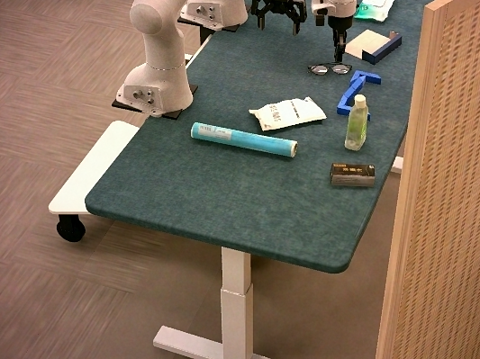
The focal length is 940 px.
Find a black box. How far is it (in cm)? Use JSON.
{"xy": [342, 175], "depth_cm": 247.8}
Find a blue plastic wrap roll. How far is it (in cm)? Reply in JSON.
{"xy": [272, 145], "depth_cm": 256.5}
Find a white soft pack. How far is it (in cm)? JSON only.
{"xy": [273, 113], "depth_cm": 268.3}
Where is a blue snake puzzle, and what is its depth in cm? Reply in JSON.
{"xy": [359, 75], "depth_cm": 285.6}
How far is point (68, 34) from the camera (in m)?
4.385
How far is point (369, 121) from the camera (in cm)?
271.8
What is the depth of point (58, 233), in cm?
334.3
